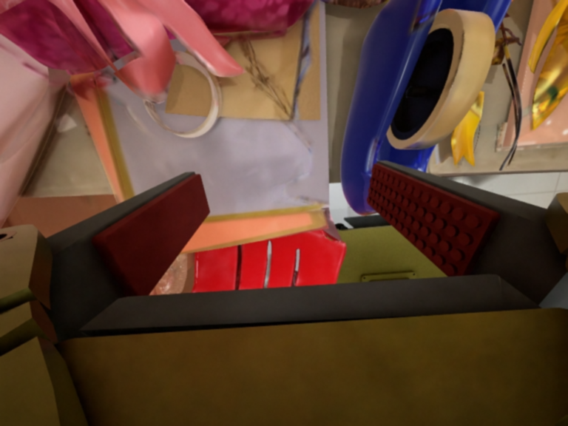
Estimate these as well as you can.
1. Tell me the distance from the camera to the tape roll at (205,126). (in cm) Return JSON.
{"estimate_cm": 21.1}
2. If you measured straight from the tape roll at (205,126) to the orange sheet at (268,225) with a ruler, what would you get? (in cm) Return JSON.
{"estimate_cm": 14.6}
3. Which is the more faraway one, the point at (401,225) or the orange sheet at (268,225)? Return JSON.
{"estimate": "orange sheet at (268,225)"}
4. Can you see whether the point at (462,5) or the point at (149,160) is farther from the camera? Return JSON.
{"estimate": "point at (149,160)"}
5. nearer the camera? the point at (367,169) or the point at (229,123)
Return JSON.
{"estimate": "point at (367,169)"}
6. Estimate depth: the point at (137,327). (in cm) Return JSON.
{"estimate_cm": 2.1}
